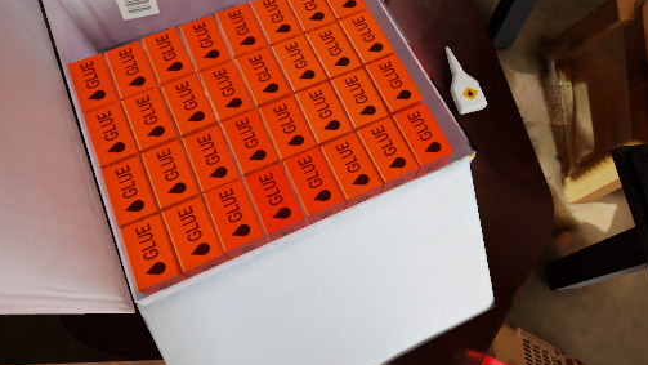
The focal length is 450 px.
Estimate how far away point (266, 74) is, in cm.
28.8
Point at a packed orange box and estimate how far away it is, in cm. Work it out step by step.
Location: (213, 48)
Edge pixels: (189, 50), (221, 37)
Apparent size = sqrt((221 - 189)**2 + (50 - 37)**2) = 35 px
Physical size ~ 2.2 cm
Distance = focal length * physical size / apparent size = 450 * 2.2 / 35 = 28.3 cm
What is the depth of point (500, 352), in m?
0.53
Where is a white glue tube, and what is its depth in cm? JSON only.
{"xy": [461, 94], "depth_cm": 51.9}
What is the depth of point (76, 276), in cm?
20.7
